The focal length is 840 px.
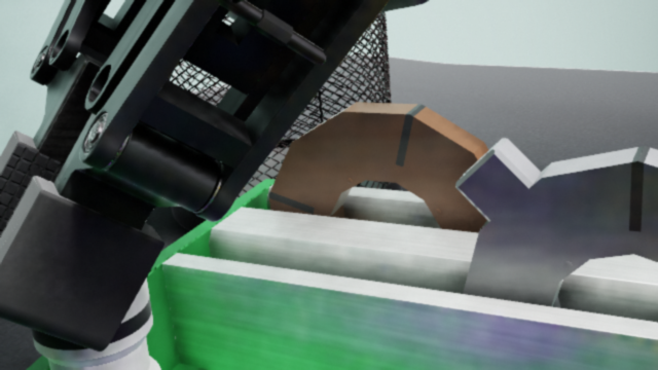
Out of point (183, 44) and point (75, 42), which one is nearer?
point (183, 44)

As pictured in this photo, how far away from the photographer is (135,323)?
0.409ft

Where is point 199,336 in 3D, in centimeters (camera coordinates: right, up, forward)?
(-2.7, -3.2, 17.7)

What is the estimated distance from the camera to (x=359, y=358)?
0.524 ft

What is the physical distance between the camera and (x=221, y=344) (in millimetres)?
175

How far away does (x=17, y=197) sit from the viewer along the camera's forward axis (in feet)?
0.422

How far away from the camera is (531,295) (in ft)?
0.486

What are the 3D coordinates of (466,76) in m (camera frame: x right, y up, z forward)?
(0.076, 0.060, 0.462)

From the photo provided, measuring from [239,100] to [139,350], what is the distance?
46 millimetres

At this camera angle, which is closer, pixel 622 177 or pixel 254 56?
pixel 254 56

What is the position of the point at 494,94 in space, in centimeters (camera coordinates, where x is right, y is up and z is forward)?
(8.3, 4.6, 42.4)

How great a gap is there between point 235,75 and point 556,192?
0.063 metres

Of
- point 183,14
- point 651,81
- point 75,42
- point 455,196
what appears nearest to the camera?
point 183,14

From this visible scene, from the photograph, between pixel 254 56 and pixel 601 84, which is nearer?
pixel 254 56

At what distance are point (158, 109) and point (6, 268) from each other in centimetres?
3.2

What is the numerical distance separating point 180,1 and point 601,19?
3.990 ft

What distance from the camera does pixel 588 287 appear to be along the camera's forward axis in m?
0.152

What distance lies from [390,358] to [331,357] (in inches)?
0.50

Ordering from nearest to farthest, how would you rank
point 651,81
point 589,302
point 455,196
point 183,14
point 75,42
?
point 183,14, point 75,42, point 589,302, point 455,196, point 651,81

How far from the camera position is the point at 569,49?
109.9 centimetres

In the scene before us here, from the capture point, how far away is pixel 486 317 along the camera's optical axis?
0.144 meters

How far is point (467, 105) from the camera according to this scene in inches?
16.10
